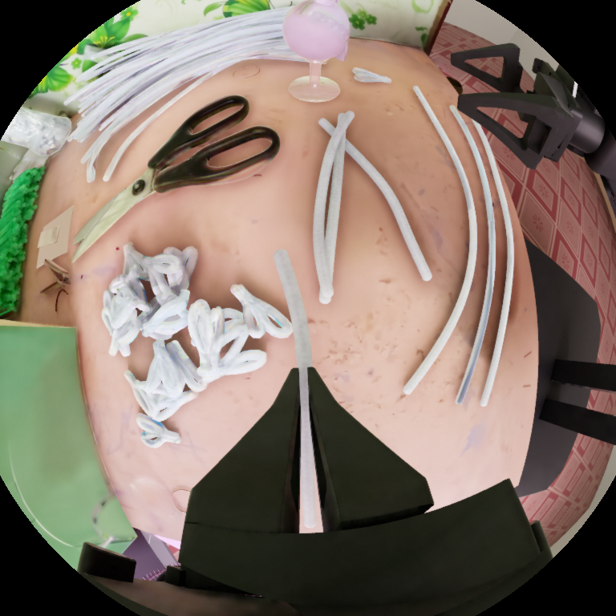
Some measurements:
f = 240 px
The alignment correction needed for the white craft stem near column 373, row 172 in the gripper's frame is 5.4 centimetres to the right and 9.5 centimetres up.
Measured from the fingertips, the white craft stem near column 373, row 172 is 14.7 centimetres away.
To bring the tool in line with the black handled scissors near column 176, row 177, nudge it left.
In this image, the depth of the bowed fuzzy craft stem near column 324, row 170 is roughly 15.0 centimetres.
